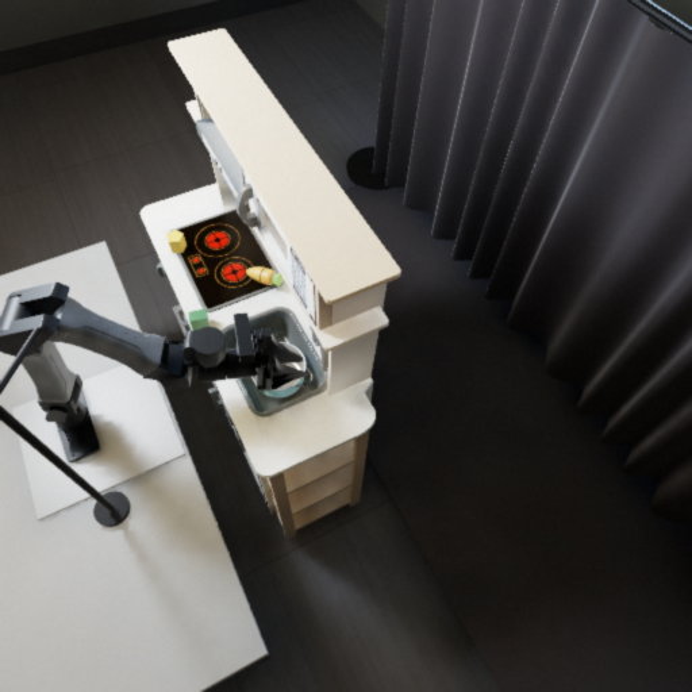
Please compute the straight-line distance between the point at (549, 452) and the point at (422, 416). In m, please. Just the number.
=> 0.39
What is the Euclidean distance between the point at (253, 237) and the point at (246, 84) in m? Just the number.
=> 0.40
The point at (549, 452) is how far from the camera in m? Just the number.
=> 1.69
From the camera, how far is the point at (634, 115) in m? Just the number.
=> 1.21
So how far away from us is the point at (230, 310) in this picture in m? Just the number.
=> 1.28
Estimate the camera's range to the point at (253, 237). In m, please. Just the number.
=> 1.39
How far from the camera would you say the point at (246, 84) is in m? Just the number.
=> 1.06
